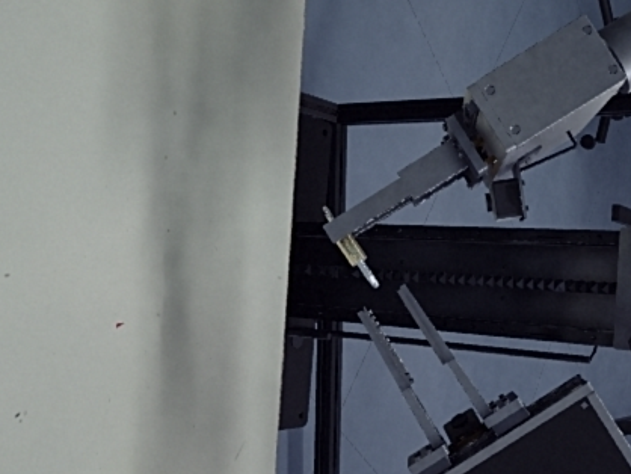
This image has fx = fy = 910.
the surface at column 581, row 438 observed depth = 52.8 centimetres
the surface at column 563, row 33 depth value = 48.1 centimetres
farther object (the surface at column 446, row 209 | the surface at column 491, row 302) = The surface at column 446, row 209
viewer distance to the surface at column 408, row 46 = 231.5 centimetres
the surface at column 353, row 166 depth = 213.4 centimetres
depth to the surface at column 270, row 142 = 71.7 centimetres
